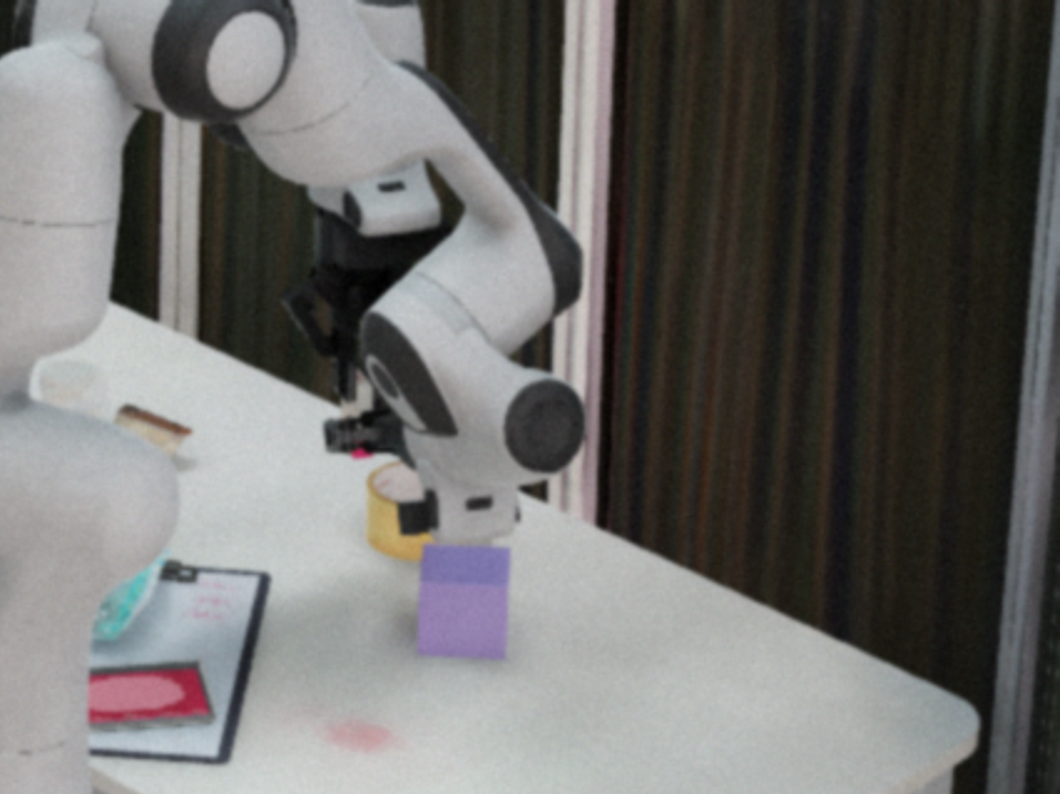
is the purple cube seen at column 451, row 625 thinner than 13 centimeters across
yes

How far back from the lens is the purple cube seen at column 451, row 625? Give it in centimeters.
around 388 centimeters

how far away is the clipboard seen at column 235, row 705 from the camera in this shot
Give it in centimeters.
around 381 centimeters

